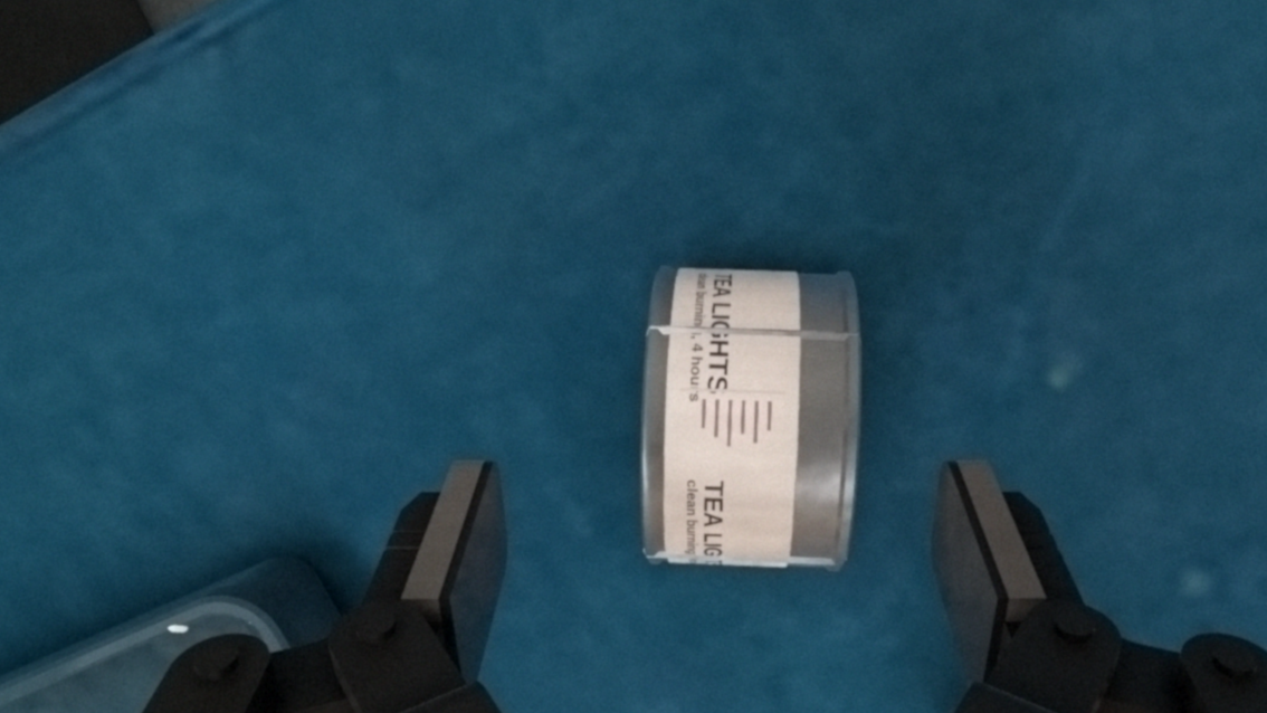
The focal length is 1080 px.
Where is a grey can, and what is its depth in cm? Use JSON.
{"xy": [822, 293], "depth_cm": 19.6}
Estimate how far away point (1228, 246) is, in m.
0.23
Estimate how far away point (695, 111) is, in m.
0.23
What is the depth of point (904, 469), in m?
0.25
